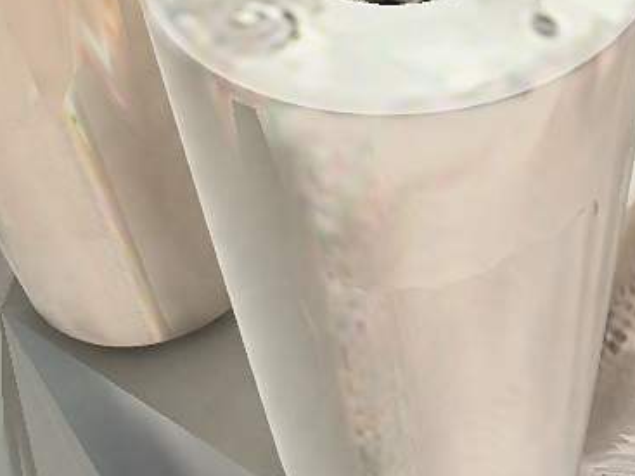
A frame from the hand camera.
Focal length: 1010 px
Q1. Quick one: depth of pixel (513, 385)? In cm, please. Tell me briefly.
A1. Estimated at 21.1 centimeters.

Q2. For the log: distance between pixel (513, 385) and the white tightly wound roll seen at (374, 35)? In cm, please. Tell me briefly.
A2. About 9.0 centimeters apart.

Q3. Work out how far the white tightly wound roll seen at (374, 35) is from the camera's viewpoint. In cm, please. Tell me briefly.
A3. Somewhere near 15.4 centimeters.

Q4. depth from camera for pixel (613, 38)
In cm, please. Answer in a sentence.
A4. It's about 15.0 centimeters away.

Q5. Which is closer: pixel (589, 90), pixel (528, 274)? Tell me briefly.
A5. Should be pixel (589, 90).

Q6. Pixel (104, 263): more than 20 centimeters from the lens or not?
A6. yes

